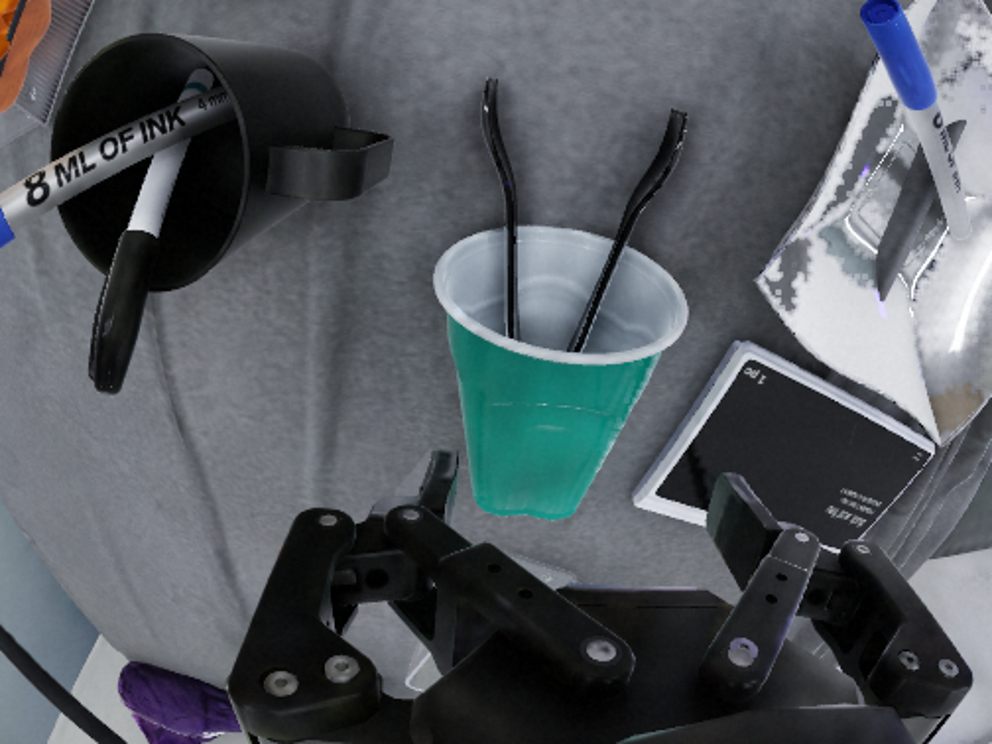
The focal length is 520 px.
Input: Are my finger tips less than 44 cm off from the pen at [947, 166]? Write 1 for yes and 0 for no.
Output: 1
Input: What vertical correction in the tool frame aligns the tool tip with point [794, 132]? (Unit: centimetres) No need to be exact.
Output: 14 cm up
Input: How much lateral travel brings the tool tip in line with the green cup at [556, 414]? (Unit: centimetres) No need to be exact.
Output: 1 cm left
